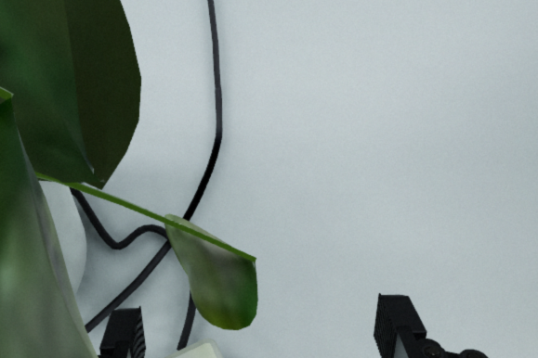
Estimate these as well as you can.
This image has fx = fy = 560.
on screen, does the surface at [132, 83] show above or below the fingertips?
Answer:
above
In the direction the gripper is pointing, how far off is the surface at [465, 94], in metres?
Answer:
0.215
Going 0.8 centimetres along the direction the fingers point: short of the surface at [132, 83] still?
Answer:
yes
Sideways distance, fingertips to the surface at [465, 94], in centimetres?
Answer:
14.8 to the right
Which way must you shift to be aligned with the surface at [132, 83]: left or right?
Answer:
left
